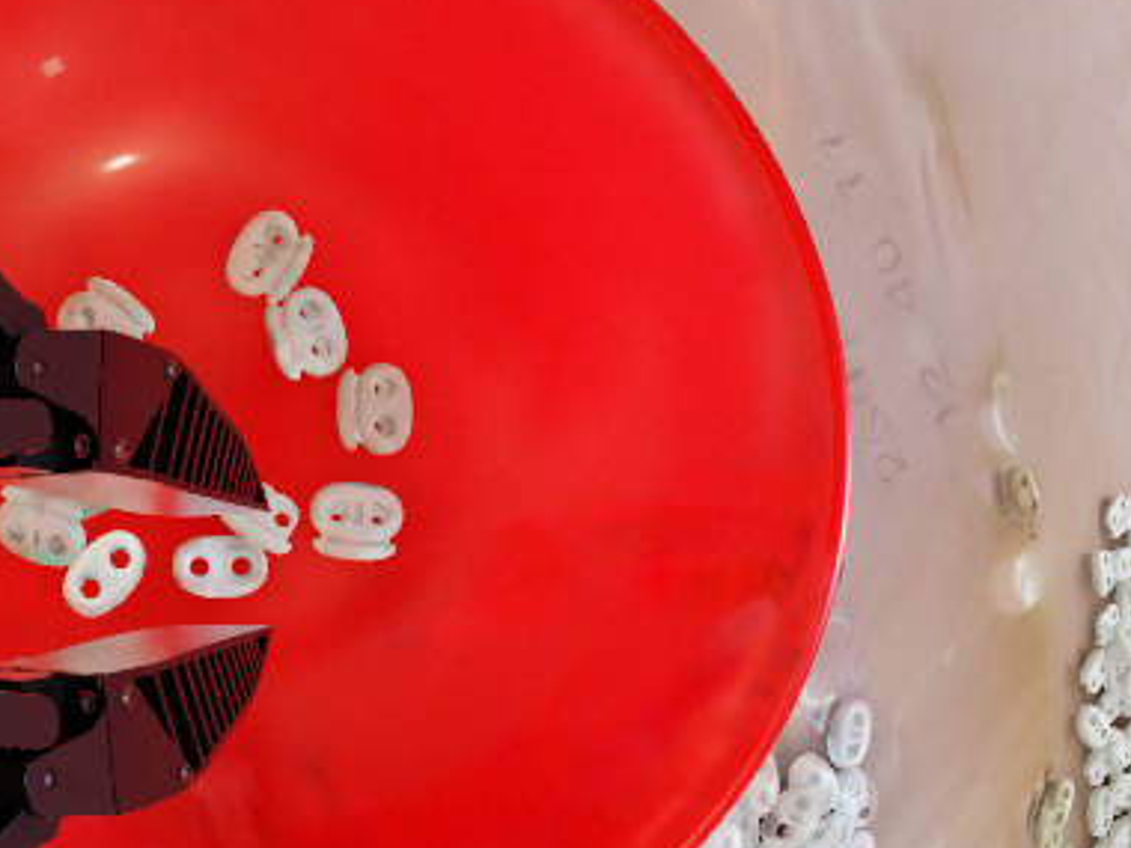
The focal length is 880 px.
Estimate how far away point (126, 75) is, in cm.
19.3
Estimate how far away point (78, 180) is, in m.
0.196
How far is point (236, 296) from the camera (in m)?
0.215
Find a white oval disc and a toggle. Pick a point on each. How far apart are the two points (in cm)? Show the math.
White oval disc: pixel (212, 548), depth ≈ 19.8 cm
Toggle: pixel (299, 334), depth ≈ 21.4 cm
Gap across the image ≈ 5.5 cm
Depth gap = 21.4 - 19.8 = 1.6 cm
Straight-line distance = √(gap across the image² + depth gap²) = √(5.5² + 1.6²) = 5.7 cm
